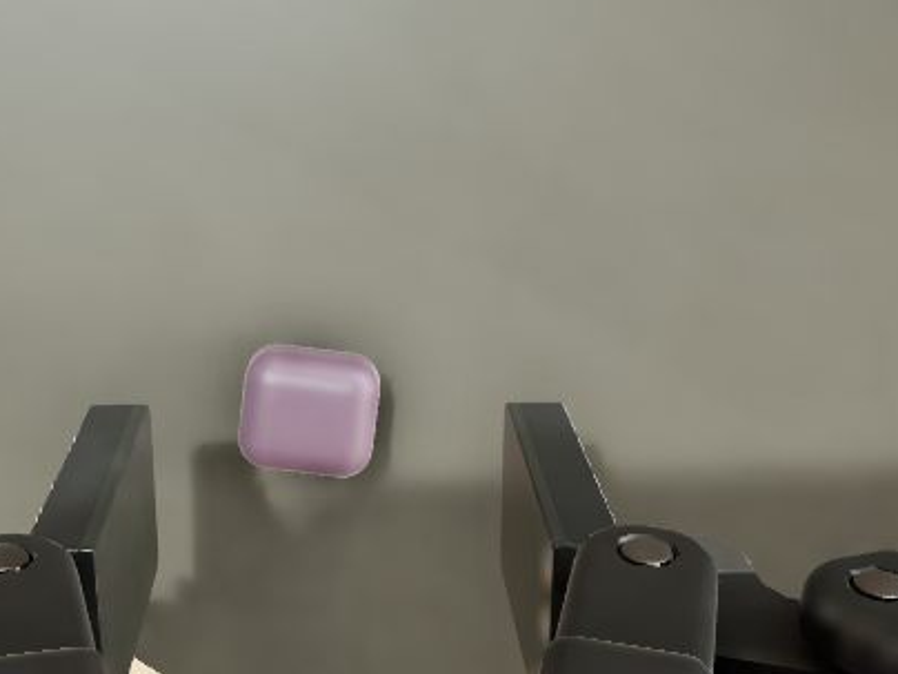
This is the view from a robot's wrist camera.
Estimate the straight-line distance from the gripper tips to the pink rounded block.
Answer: ~17mm.
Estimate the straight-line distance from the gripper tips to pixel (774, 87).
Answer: ~78mm.
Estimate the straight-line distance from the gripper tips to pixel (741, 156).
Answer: ~70mm.
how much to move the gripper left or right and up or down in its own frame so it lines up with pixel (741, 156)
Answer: 55mm to the right and 32mm up.
